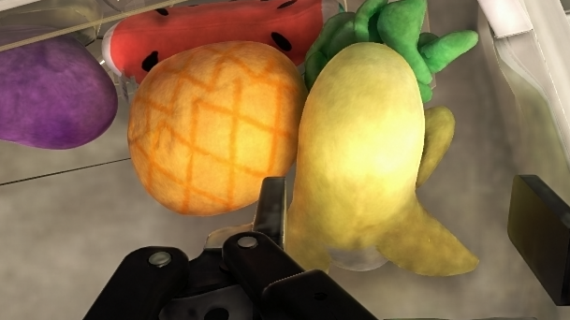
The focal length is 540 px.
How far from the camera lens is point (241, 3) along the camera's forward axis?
30.1cm

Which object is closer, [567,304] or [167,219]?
[567,304]

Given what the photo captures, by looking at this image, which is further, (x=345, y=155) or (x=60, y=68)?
(x=60, y=68)

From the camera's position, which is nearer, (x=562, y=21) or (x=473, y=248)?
(x=473, y=248)

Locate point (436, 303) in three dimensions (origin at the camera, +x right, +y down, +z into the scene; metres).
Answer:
(0.079, 0.075, 0.281)

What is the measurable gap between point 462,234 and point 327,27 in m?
0.138

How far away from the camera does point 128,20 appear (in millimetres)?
298

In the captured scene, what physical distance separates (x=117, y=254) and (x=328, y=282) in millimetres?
293

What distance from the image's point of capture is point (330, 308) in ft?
0.301

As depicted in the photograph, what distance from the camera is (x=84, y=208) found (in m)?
0.394

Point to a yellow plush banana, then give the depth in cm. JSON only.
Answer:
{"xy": [364, 160], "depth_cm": 21.1}

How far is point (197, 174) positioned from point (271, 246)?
0.128m

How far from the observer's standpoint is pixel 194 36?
11.46 inches

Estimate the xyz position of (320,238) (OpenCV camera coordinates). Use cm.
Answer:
(1.6, 3.5, 24.4)

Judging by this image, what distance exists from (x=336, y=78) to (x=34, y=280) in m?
0.273

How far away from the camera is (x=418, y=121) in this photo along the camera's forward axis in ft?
0.697

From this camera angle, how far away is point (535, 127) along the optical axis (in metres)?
0.240

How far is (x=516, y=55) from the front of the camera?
0.236 m
